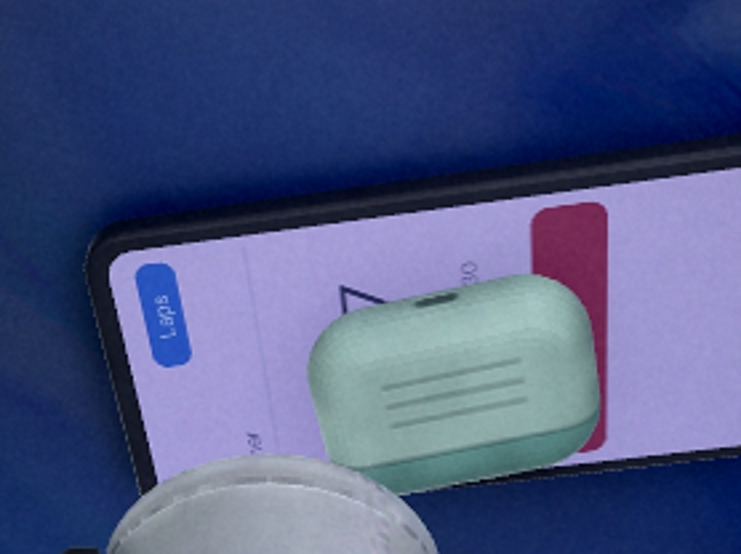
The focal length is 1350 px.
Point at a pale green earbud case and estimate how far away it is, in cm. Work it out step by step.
Pixel: (459, 355)
Endpoints: (317, 413), (594, 357)
Size in pixels = sqrt((594 - 317)^2 + (413 - 357)^2) = 283 px
True size ≈ 5.9 cm
Distance = focal length * true size / size in pixels = 1350 * 5.9 / 283 = 28.1 cm
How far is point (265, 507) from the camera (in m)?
0.108
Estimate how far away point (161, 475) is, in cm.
32.3
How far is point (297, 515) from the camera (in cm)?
10.7
